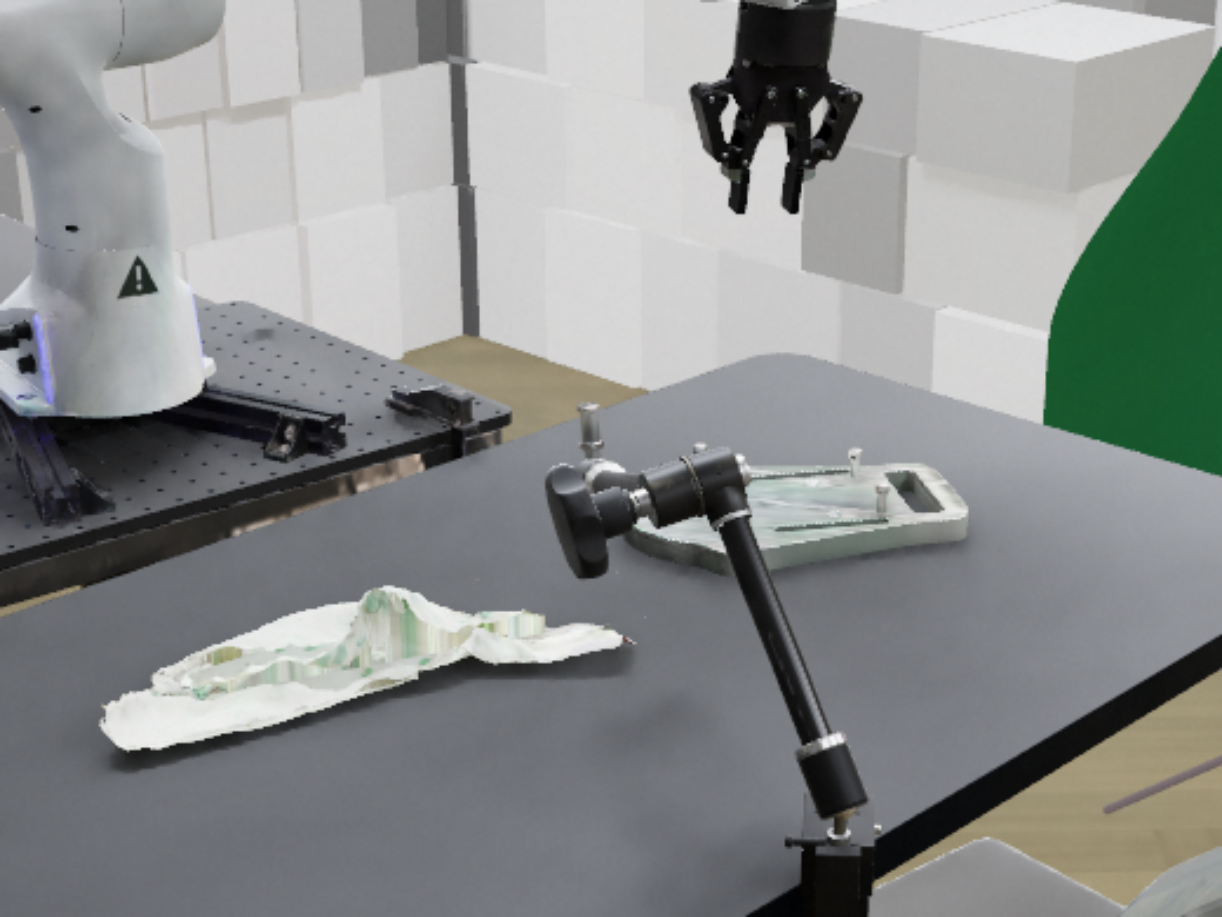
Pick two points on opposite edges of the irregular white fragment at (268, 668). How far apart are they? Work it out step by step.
Physical size ≈ 31.3 cm
Endpoints: (101, 707), (524, 611)
Size in pixels = √((524 − 101)² + (707 − 611)²) = 434 px
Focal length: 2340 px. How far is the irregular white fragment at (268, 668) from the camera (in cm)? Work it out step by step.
Depth = focal length × physical size / size in pixels = 2340 × 31.3 / 434 = 168.8 cm
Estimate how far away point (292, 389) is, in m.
2.195
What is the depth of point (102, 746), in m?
1.576
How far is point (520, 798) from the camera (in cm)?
151.7
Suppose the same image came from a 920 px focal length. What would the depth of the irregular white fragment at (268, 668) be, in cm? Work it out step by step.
Depth = focal length × physical size / size in pixels = 920 × 31.3 / 434 = 66.4 cm
